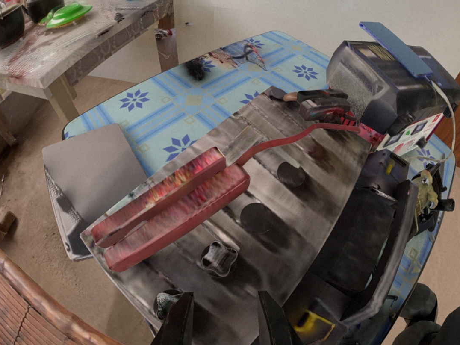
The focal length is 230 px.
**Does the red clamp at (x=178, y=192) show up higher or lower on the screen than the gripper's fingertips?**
higher

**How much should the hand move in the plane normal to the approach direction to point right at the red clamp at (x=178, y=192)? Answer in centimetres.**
2.8 centimetres left, then 3.8 centimetres up

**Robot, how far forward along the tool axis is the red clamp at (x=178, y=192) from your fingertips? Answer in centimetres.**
approximately 4.1 centimetres

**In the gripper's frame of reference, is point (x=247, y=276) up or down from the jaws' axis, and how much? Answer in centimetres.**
1.7 centimetres down

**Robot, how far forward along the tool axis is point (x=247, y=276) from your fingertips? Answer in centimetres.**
approximately 2.6 centimetres

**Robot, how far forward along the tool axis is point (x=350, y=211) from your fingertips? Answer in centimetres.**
approximately 12.0 centimetres

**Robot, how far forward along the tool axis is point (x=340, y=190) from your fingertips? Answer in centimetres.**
approximately 8.4 centimetres

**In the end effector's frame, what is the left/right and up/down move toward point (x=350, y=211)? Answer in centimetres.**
13.7 centimetres right, then 3.9 centimetres down

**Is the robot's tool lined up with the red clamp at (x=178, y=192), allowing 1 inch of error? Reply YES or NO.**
NO

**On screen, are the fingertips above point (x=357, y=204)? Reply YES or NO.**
NO

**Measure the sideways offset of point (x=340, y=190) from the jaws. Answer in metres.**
0.095 metres right

